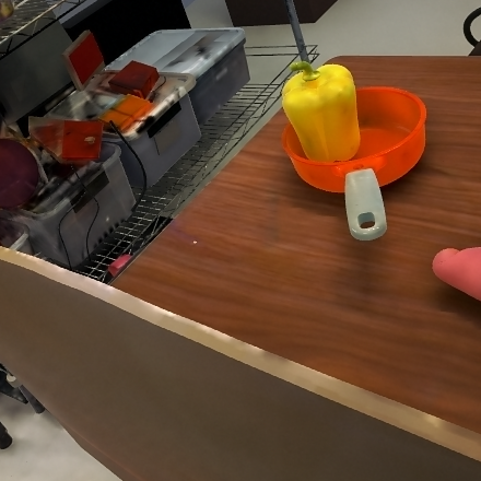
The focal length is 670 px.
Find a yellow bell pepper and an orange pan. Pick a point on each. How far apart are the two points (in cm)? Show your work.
Yellow bell pepper: at (323, 138), depth ≈ 42.5 cm
Orange pan: at (405, 144), depth ≈ 39.2 cm
Offset across the image ≈ 4.0 cm
Depth offset = 42.5 - 39.2 = 3.3 cm
Straight-line distance = √(offset across the image² + depth offset²) = √(4.0² + 3.3²) = 5.2 cm
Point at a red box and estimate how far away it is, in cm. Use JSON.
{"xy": [141, 81], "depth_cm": 179.1}
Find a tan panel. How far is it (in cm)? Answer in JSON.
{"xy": [149, 394], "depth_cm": 20.2}
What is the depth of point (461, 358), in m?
0.29
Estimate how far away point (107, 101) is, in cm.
184.1
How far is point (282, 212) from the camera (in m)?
0.43
